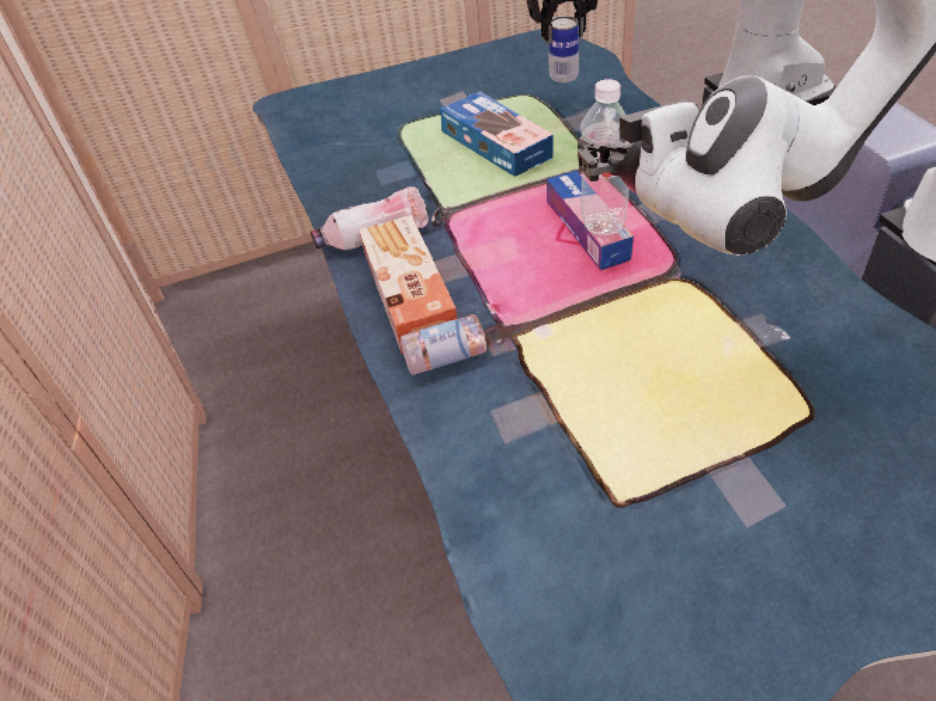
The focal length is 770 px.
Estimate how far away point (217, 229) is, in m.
2.140
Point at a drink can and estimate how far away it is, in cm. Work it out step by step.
Location: (557, 51)
Edge pixels: (563, 15), (563, 82)
Size in pixels = 82 - 15 = 67 px
Real size ≈ 11.5 cm
Depth = focal length * real size / size in pixels = 770 * 11.5 / 67 = 132.2 cm
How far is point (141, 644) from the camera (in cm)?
126.6
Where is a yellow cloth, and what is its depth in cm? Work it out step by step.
Location: (648, 382)
Edge pixels: (525, 372), (813, 419)
Size in pixels = sqrt((813 - 525)^2 + (419 - 372)^2) = 292 px
Real size ≈ 36.4 cm
Depth = focal length * real size / size in pixels = 770 * 36.4 / 292 = 96.0 cm
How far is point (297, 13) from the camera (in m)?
1.833
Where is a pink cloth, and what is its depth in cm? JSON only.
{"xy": [502, 240], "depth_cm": 120.8}
